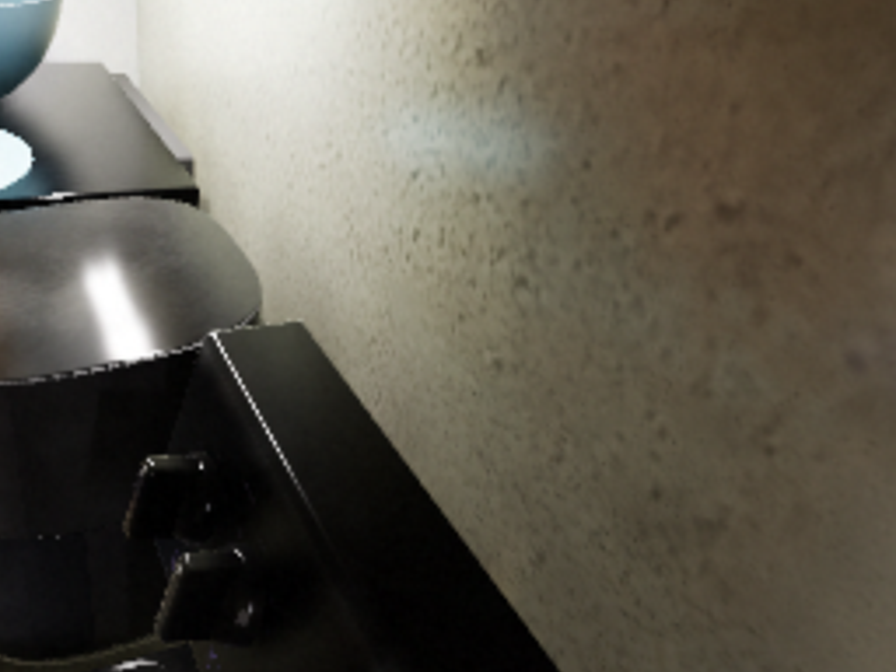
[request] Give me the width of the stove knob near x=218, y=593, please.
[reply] ~1.8 inches
